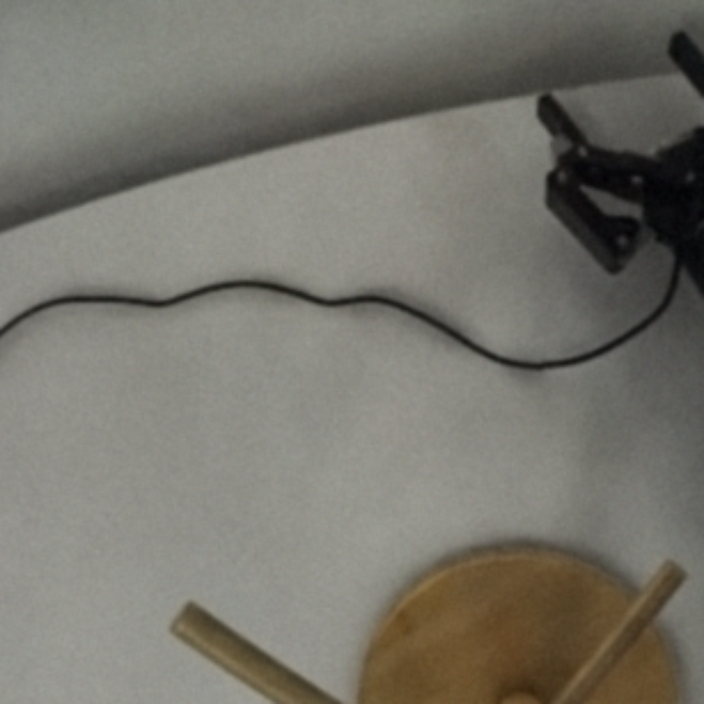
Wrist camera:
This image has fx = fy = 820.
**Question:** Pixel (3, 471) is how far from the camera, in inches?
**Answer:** It's about 19.0 inches away.

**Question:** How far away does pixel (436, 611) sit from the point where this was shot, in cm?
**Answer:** Roughly 39.0 centimetres from the viewpoint.

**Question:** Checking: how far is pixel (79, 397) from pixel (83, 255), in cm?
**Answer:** The distance is about 9.3 centimetres.

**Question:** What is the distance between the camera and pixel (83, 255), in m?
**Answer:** Maybe 0.513 metres.

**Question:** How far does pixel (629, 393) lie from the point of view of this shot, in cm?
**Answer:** Depth: 41.5 centimetres.

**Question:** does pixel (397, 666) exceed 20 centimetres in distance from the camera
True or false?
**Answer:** true

